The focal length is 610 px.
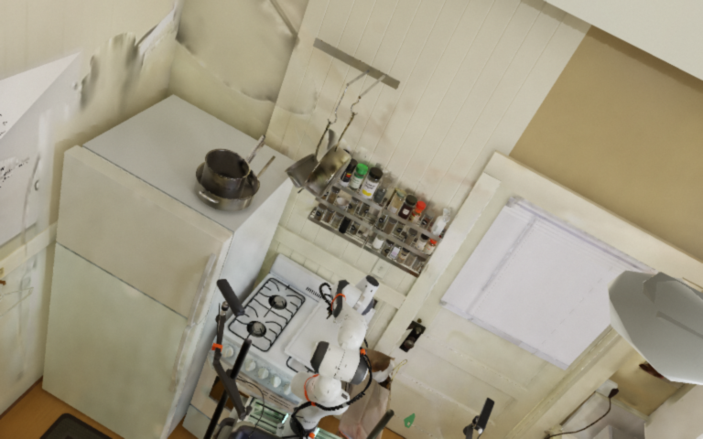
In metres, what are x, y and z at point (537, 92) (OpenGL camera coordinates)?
(0.736, 0.501, -2.415)

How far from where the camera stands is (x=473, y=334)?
3324 millimetres

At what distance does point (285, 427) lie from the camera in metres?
2.639

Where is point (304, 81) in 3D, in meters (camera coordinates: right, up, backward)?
(-0.212, 0.619, -2.746)

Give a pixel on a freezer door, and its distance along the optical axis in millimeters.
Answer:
(150,245), 2477 millimeters

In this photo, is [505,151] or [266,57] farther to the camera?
[266,57]

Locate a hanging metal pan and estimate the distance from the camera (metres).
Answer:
[318,186], 2.549 metres

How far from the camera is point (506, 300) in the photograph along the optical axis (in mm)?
3102

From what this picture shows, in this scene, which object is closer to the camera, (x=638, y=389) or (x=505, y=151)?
(x=505, y=151)

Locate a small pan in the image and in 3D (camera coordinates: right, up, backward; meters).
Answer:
[231,165], at (-0.504, 0.224, -2.558)

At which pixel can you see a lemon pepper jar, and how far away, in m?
(373, 178), 2.793 m

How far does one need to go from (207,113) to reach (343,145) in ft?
2.257

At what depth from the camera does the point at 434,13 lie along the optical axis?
239.4 cm

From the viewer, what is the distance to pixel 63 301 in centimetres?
287.7

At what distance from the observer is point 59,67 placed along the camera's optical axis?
2.188m

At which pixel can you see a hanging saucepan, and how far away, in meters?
(300, 173), 2.629 meters

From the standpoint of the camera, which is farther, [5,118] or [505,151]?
[505,151]

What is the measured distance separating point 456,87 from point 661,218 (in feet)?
3.273

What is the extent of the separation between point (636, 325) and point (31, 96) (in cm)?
202.4

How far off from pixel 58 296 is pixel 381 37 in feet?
6.252

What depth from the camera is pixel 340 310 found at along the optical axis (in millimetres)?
2388

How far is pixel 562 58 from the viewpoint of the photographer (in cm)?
231.6

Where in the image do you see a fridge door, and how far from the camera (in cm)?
(123,372), 299.8 cm
